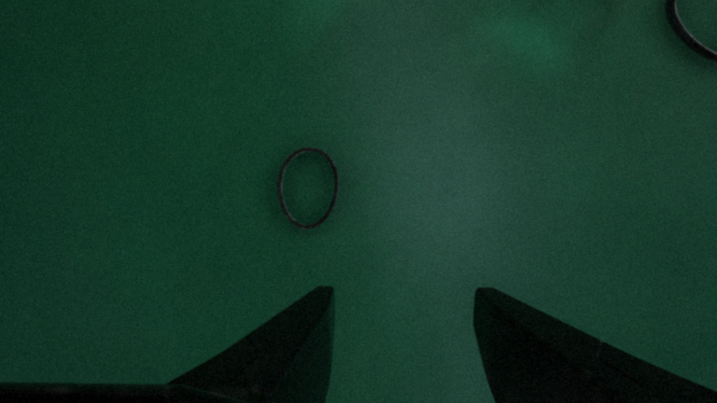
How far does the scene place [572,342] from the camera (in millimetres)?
72

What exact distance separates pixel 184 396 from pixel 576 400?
0.055m

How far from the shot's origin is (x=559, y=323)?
0.081 meters

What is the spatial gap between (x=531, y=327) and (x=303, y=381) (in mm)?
42

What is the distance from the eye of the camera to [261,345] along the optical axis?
0.070 m

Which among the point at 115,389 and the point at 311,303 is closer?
the point at 115,389

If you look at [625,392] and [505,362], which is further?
[505,362]

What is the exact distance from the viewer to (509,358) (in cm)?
8.4

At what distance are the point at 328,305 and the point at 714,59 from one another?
0.162 metres

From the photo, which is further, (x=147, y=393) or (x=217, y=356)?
(x=217, y=356)

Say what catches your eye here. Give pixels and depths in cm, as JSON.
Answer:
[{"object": "loose rubber ring", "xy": [336, 178], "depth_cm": 15.7}]

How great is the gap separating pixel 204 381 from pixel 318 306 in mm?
34

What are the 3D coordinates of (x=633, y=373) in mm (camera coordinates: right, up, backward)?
(39, -24, -61)

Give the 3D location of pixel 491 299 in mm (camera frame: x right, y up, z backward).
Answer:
(29, -22, -95)

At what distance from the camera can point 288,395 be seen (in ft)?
0.213

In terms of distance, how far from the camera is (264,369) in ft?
0.203

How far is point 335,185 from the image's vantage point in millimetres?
157

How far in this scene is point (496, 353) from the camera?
0.296 ft
